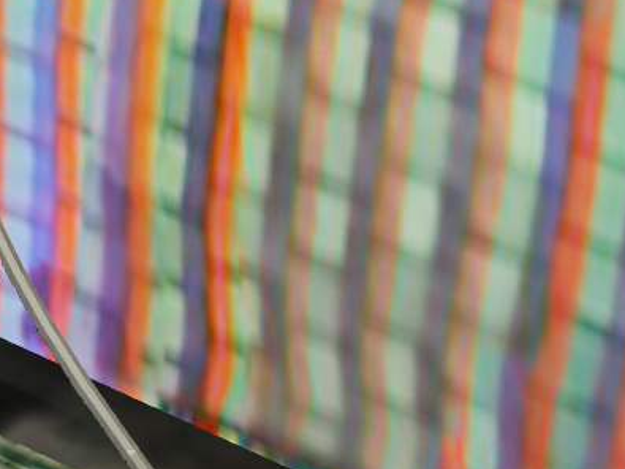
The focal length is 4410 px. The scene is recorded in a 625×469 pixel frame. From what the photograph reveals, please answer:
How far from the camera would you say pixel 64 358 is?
0.963 m

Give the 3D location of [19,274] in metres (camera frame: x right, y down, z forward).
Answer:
(-0.064, 0.009, 0.968)

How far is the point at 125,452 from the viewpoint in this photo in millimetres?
958

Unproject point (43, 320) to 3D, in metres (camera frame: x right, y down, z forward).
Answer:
(-0.059, 0.019, 0.965)

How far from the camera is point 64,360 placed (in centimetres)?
96.3

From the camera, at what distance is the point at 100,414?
96.0cm

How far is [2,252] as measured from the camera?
96.9 cm

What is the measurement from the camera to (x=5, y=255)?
3.179ft

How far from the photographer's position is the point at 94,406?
96.0 centimetres

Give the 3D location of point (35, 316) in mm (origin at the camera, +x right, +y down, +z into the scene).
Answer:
(-61, 18, 966)

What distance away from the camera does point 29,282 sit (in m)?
0.968

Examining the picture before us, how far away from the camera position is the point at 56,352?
96.4 centimetres
